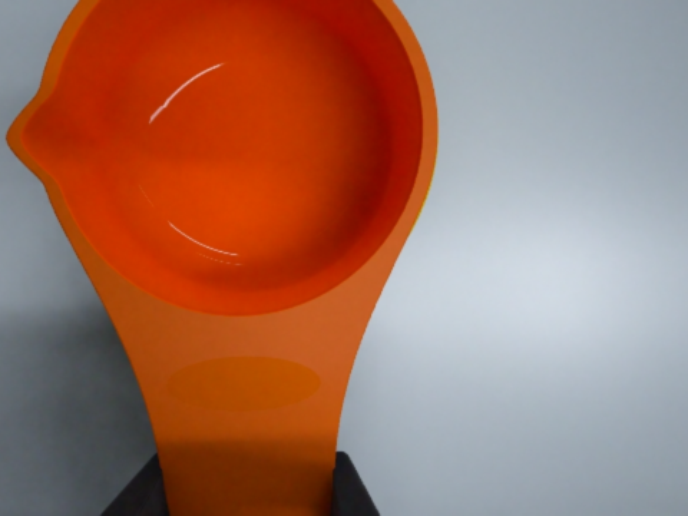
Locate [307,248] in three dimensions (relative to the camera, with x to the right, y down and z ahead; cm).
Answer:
(-0.9, -0.2, 13.8)

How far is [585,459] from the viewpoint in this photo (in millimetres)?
191

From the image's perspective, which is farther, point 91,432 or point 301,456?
point 91,432

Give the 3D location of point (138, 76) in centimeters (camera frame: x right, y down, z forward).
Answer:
(-4.6, -4.1, 12.8)

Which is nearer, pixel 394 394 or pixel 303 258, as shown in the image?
pixel 303 258

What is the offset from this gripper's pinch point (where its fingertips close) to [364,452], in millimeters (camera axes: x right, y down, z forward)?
(26, 18, 68)

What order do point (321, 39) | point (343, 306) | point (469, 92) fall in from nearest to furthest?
point (343, 306) < point (321, 39) < point (469, 92)

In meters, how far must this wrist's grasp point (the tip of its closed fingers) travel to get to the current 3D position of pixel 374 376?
0.07

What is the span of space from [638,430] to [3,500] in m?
0.21

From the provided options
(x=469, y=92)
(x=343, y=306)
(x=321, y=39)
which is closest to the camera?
(x=343, y=306)

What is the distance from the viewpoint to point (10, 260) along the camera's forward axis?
179 mm

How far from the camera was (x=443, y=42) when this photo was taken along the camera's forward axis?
181 millimetres

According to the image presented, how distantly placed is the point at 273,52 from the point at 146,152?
38 mm

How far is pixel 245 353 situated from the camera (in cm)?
10.5

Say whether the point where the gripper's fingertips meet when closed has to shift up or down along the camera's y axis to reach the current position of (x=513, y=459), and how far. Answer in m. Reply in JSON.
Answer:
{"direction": "down", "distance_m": 0.020}

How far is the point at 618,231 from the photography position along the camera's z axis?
187 mm

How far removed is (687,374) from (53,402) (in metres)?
0.20

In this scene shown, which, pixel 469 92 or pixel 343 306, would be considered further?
pixel 469 92

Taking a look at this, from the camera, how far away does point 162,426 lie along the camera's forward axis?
10.5cm

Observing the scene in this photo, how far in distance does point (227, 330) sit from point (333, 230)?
0.142 feet

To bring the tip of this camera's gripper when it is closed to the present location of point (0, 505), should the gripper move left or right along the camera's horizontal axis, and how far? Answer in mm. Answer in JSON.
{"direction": "left", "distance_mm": 94}

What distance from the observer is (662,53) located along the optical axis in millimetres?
184

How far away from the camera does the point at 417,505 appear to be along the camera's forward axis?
19.0cm

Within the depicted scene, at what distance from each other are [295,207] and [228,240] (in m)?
0.02

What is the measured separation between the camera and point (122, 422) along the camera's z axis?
0.603ft

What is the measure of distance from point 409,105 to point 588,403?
0.13 metres

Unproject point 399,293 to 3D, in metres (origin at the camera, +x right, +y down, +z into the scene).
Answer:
(0.017, 0.011, 0.185)
